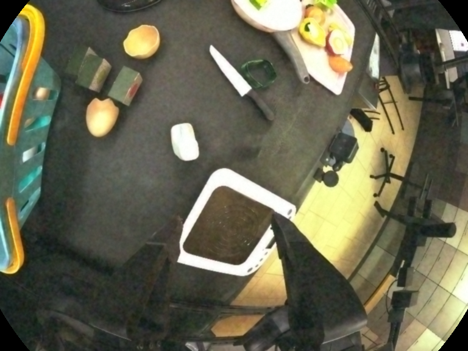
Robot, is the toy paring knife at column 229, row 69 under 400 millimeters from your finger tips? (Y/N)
Y
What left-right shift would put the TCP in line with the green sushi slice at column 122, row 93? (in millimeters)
112 millimeters to the left
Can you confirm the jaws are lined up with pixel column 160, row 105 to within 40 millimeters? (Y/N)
N
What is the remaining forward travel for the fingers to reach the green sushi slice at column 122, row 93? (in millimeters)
109 millimeters
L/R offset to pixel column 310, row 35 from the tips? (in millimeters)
128 millimeters to the right
